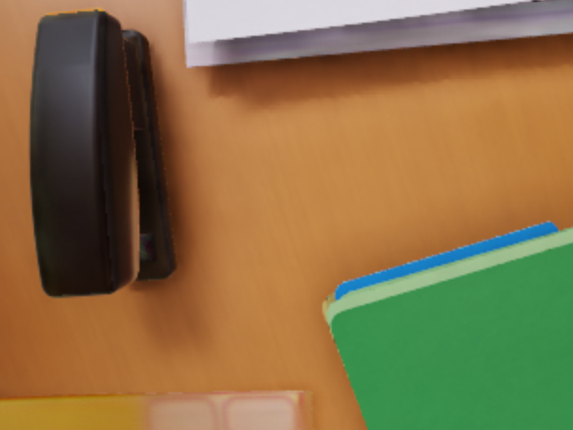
The distance from the camera to the black stapler @ (89, 221) is 15.9 centimetres.
From the blue folder @ (400, 270) to the black stapler @ (89, 221) it is 12.6 centimetres.
Of the two, the spot at (168, 210) and the blue folder @ (400, 270), the farther is the spot at (168, 210).
From the viewpoint of this photo, the spot at (259, 27) is 16.1 centimetres away.
